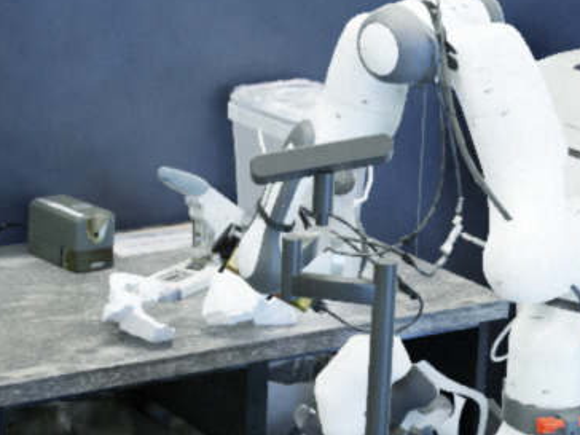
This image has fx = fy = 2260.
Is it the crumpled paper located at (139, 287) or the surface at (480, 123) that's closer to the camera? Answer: the surface at (480, 123)
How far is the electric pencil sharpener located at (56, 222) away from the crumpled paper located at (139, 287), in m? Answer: 0.38 metres
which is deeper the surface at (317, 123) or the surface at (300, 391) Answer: the surface at (300, 391)
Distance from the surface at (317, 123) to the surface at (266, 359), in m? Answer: 0.60 metres
